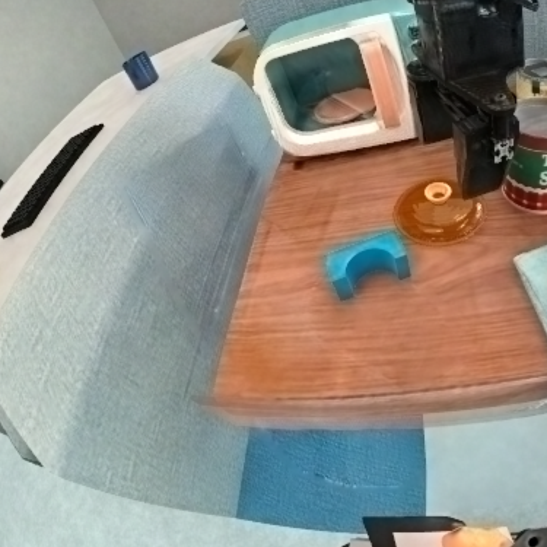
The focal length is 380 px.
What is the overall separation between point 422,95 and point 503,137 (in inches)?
3.05

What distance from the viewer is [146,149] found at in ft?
1.459

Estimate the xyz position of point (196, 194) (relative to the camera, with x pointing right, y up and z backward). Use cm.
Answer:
(-9.8, 9.7, -45.9)

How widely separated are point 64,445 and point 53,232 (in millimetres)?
215

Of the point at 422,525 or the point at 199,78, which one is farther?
the point at 199,78

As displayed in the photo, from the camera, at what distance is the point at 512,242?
0.265m

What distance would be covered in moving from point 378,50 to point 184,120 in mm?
296

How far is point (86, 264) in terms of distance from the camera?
341 millimetres

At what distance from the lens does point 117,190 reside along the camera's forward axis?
15.72 inches

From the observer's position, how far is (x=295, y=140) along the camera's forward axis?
40.9cm

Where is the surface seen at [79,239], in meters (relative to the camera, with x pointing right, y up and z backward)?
(-0.201, 0.031, -0.354)

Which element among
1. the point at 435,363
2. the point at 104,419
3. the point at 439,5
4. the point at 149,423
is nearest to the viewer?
the point at 439,5

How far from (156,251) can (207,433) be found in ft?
0.691

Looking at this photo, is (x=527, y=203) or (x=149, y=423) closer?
(x=527, y=203)

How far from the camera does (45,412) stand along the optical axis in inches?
10.21

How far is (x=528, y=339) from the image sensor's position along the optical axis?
8.51 inches

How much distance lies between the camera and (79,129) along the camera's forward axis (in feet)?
3.264
